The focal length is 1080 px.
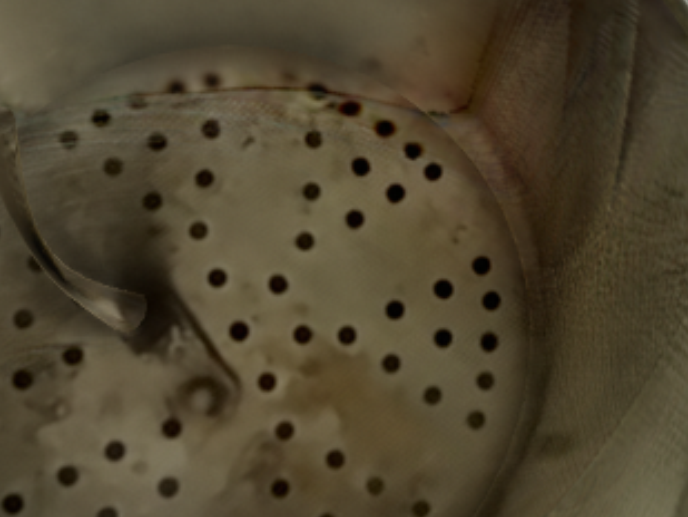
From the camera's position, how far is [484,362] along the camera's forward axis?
0.813 feet

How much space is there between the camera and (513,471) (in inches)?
9.62

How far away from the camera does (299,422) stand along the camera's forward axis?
0.800 feet

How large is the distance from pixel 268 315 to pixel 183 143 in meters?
0.043

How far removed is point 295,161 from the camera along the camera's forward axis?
25.0 centimetres

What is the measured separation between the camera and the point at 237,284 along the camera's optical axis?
246 millimetres

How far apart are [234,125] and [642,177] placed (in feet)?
0.316

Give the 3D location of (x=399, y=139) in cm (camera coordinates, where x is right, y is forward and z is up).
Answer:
(1.3, 25.2, 2.8)

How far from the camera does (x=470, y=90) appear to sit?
0.240m

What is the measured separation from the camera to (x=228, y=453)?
24.2 cm

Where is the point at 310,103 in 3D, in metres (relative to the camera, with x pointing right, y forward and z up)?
(-0.008, 0.252, 0.036)

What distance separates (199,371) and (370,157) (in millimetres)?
60

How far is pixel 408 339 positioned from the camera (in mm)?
247

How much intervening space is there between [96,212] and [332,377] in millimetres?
63

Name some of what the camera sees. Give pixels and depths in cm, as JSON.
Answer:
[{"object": "perforated steamer insert", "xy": [145, 353], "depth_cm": 24.3}]
